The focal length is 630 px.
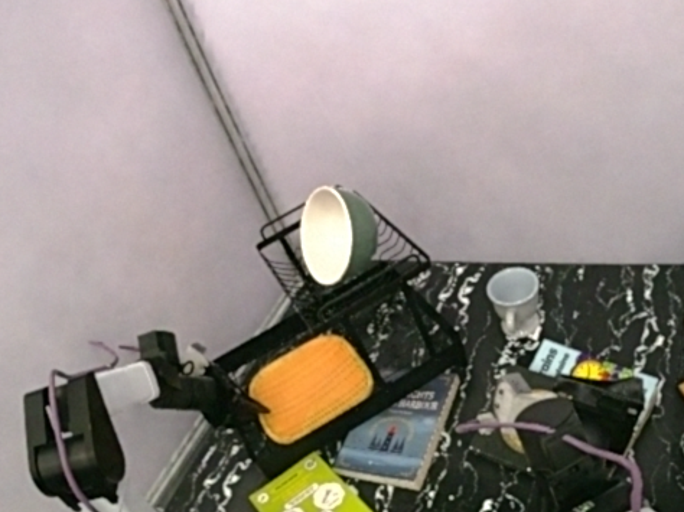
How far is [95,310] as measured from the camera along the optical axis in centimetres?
98.0

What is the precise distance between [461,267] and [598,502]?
0.781 metres

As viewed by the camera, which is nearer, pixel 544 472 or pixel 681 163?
pixel 544 472

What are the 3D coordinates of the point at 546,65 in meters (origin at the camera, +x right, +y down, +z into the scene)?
(0.319, -0.293, 0.905)

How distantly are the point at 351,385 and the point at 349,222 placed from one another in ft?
0.955

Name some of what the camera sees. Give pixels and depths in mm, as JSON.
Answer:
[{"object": "blue book", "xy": [373, 453], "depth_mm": 946}, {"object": "light blue grey mug", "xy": [517, 287], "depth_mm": 1058}, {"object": "black wire dish rack", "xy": [243, 355], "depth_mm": 1180}]

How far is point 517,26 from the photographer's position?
2.884ft

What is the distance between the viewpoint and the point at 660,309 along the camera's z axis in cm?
97.2

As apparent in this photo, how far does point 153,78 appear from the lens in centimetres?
106.0

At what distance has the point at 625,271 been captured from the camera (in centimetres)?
106.4

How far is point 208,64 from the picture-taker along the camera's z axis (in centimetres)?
113.4

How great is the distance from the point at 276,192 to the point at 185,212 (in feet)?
0.816

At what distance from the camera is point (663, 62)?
2.691 ft

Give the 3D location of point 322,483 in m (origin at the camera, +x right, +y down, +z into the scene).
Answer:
(-0.031, 0.354, 0.927)

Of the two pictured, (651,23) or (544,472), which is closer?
(544,472)

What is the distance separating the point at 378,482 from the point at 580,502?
46.5 centimetres

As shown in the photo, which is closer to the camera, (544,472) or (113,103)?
(544,472)

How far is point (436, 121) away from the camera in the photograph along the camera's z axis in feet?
3.477
